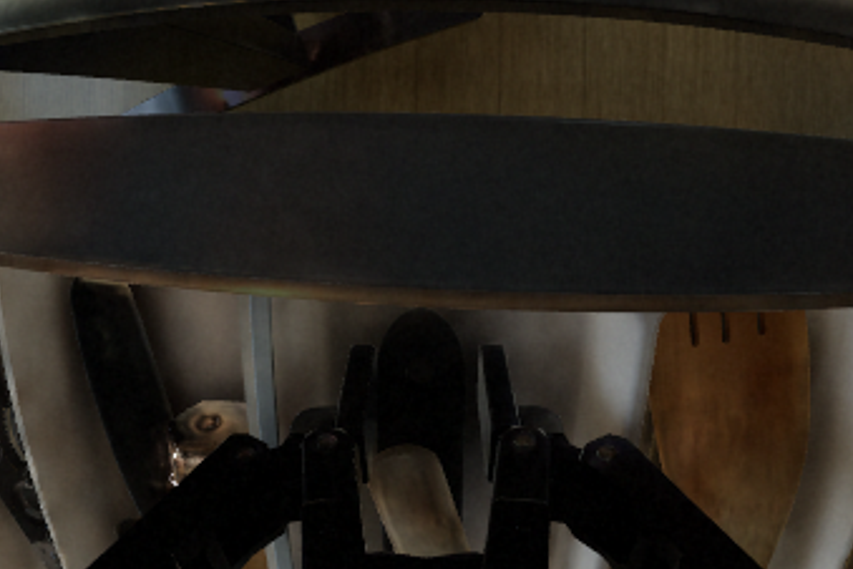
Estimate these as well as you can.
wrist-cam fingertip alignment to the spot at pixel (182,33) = left by 7.7 inches, up by 3.3 inches
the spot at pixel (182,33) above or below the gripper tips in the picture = above
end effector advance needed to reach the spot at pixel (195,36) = 12.6 inches
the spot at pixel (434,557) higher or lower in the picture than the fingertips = lower
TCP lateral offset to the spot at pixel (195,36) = left by 7.6 inches
